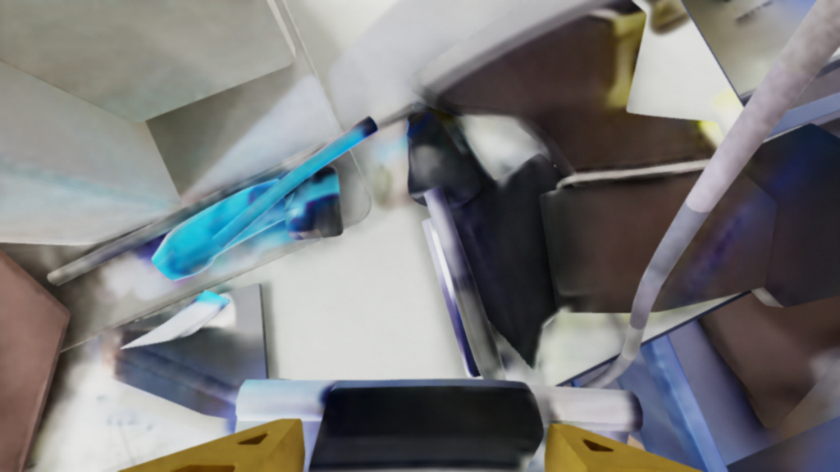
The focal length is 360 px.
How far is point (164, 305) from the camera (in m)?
0.17
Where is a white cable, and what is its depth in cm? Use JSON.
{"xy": [813, 34], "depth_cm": 5.1}
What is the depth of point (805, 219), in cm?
18.3
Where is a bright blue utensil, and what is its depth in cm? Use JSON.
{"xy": [204, 239], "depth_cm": 15.7}
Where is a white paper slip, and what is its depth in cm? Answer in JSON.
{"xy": [188, 319], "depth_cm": 17.0}
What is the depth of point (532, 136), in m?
0.19
